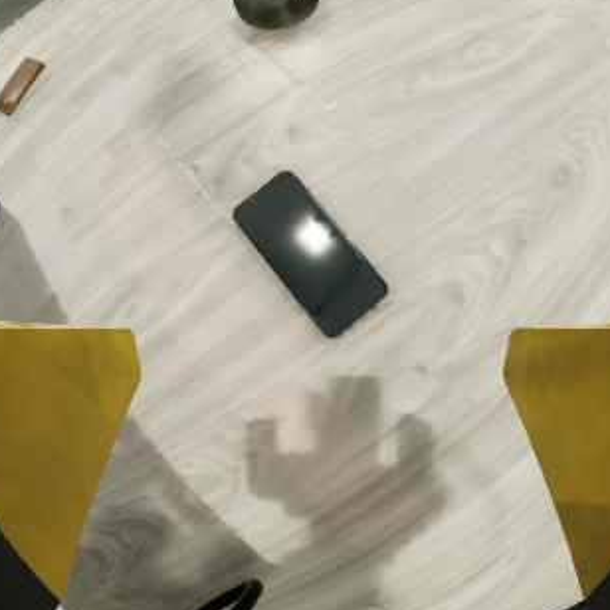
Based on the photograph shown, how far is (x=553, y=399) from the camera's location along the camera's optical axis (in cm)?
6.3

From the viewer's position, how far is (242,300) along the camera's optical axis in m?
0.327

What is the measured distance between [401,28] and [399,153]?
0.589 ft

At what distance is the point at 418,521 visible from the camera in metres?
0.304

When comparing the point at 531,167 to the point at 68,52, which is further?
the point at 68,52

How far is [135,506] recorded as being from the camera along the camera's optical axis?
1.054ft

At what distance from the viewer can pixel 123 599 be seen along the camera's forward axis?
31.5 cm

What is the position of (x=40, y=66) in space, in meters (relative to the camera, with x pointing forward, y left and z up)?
(0.357, 0.397, 0.335)

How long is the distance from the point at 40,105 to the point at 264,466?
1.744 ft

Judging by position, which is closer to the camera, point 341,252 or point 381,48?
point 341,252

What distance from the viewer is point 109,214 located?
0.341m

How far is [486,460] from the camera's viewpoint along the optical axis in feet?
0.996

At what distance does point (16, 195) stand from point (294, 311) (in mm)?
387

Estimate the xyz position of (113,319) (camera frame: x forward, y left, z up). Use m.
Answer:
(0.333, 0.191, -0.018)

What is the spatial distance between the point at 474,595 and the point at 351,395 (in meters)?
0.291

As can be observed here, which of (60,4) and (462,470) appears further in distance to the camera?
(60,4)

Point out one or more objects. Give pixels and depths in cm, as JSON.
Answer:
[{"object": "brown wallet", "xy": [6, 101], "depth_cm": 35.4}, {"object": "black phone", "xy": [355, 284], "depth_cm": 31.1}]

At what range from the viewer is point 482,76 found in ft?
1.068
